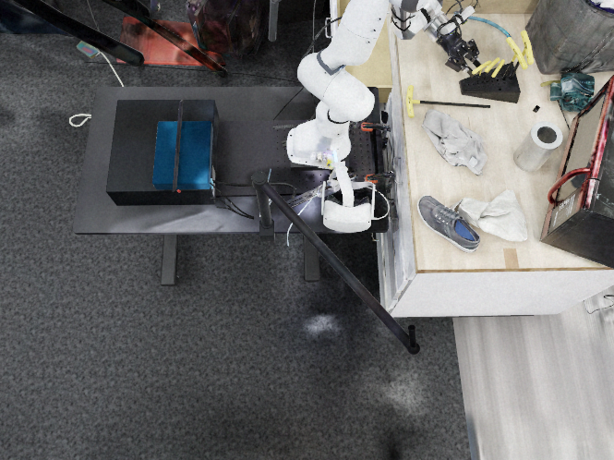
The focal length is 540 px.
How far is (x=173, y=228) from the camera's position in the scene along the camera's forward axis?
71.93 inches

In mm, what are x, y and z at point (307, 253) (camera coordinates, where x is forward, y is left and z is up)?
(2484, -1, -109)

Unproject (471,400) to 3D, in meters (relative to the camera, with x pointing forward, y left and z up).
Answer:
(2.339, -0.725, -0.751)

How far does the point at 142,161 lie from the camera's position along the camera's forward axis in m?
1.795

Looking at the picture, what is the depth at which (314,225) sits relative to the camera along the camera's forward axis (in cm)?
183.6

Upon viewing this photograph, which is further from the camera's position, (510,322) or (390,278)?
(510,322)

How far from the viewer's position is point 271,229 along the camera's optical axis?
182.2 centimetres

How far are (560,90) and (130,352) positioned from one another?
205.1cm

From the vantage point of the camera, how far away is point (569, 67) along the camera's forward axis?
1.881 m

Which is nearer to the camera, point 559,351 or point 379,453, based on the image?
point 379,453

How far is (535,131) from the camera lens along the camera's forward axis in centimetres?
167.5

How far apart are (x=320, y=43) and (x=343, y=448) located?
2152 millimetres

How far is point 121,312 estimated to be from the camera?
8.123ft

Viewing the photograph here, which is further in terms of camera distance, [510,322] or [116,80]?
[116,80]

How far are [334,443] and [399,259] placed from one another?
2.930ft

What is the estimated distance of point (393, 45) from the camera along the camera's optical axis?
211.0cm

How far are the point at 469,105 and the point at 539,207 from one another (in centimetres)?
43.1
